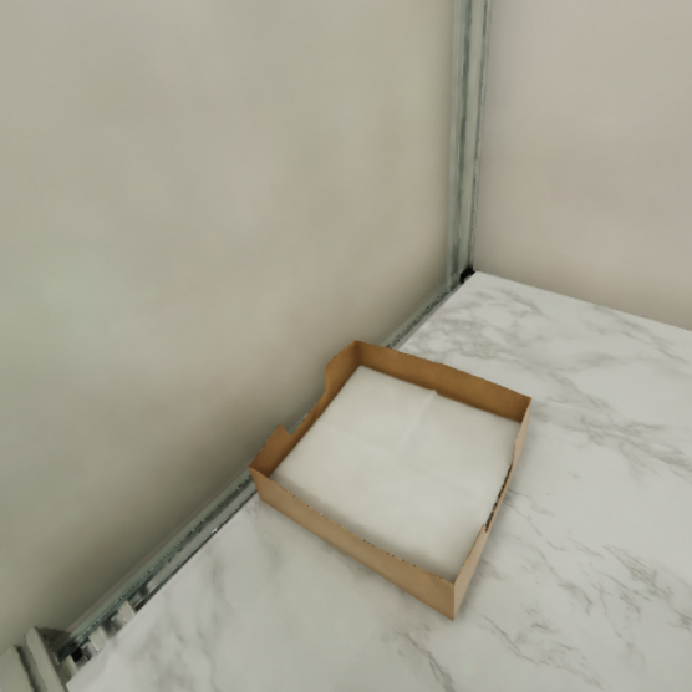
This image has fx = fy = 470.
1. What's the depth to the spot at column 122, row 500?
Close to 445 millimetres.
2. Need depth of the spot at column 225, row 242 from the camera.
Somewhere near 421 millimetres.
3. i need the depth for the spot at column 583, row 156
Maybe 603 millimetres.
